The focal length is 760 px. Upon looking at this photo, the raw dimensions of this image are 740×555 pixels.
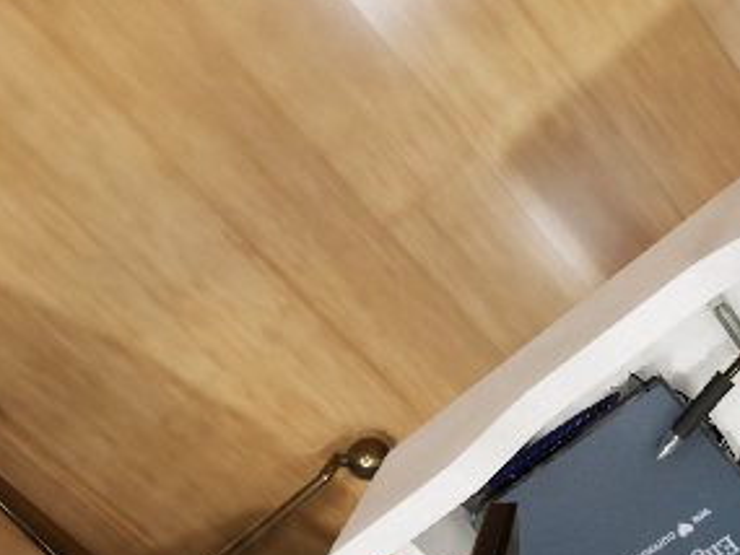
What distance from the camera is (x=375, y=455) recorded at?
3.145 feet

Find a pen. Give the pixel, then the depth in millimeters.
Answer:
(715, 390), 334 millimeters

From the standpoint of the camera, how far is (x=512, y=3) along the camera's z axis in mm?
821

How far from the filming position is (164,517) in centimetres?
113.2

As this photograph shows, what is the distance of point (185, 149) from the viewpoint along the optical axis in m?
0.976

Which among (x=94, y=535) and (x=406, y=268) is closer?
(x=406, y=268)

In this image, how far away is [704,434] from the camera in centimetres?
34.6

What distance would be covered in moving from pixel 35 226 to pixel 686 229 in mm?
878

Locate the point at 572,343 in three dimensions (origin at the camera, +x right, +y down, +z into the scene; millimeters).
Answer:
(91, 29, 330)

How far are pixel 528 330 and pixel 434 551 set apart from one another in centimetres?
55.4

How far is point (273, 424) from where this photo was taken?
1.044 m

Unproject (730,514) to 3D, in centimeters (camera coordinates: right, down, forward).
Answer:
(18.5, 12.3, 35.1)

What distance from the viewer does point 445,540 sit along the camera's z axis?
0.394 m

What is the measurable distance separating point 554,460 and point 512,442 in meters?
0.064

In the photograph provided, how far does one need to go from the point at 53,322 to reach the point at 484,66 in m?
0.616

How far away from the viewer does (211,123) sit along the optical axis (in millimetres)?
958
